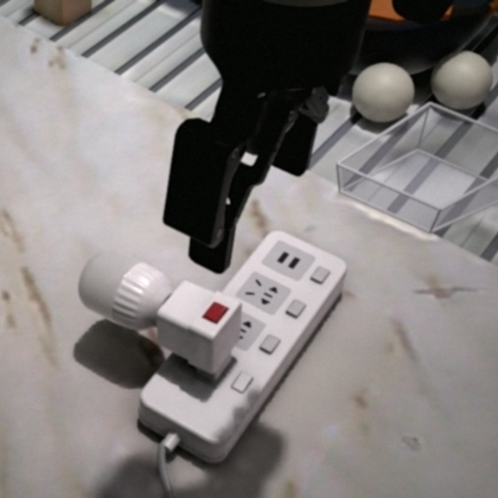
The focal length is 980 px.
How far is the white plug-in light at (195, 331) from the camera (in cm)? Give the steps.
Actual size: about 5.1 cm
Edge pixels: (184, 357), (214, 292)
Size in pixels = sqrt((214 - 184)^2 + (357 - 292)^2) = 72 px
Depth = focal length * actual size / size in pixels = 980 * 5.1 / 72 = 69.4 cm
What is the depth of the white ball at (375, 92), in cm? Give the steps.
Actual size: about 5.7 cm
Edge pixels: (352, 92), (414, 92)
Size in pixels = 414 - 352 = 62 px
Depth = focal length * actual size / size in pixels = 980 * 5.7 / 62 = 90.1 cm
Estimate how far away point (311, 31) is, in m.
0.41
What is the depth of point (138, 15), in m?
1.09
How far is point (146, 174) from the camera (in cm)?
90.6
